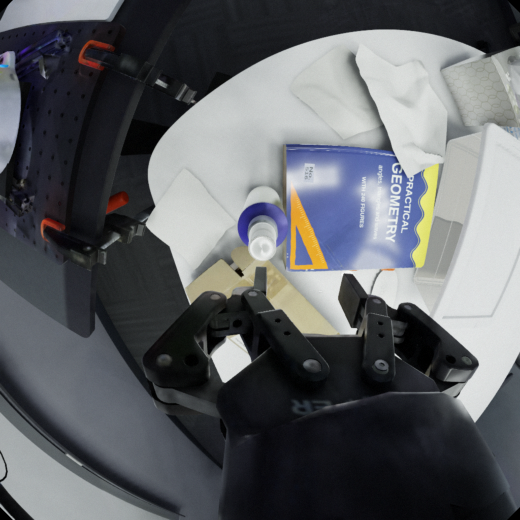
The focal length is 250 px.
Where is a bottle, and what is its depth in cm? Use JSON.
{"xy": [268, 200], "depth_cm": 24.7}
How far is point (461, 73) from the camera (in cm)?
21.5
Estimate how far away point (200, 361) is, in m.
0.076
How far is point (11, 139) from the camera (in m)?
0.150
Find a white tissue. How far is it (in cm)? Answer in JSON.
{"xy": [183, 231], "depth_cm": 38.8}
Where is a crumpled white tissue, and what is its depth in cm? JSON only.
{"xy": [423, 141], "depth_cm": 29.9}
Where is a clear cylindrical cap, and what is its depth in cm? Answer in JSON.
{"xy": [259, 249], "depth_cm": 19.3}
